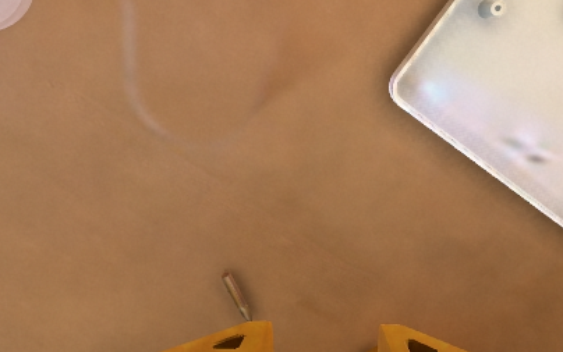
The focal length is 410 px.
Operator: Is the spot at [434, 54] out past 0.26 meters from the camera? True or false?
Robot: false
Operator: Estimate the distance between the camera and the spot at [434, 70]. I need it in metres.
Robot: 0.134
Operator: How far does the camera sit from the spot at [538, 196]? I need it in metres.
Robot: 0.150
Operator: how far away is the spot at [453, 89] from the camera in this shot
I need it in metres.
Robot: 0.136
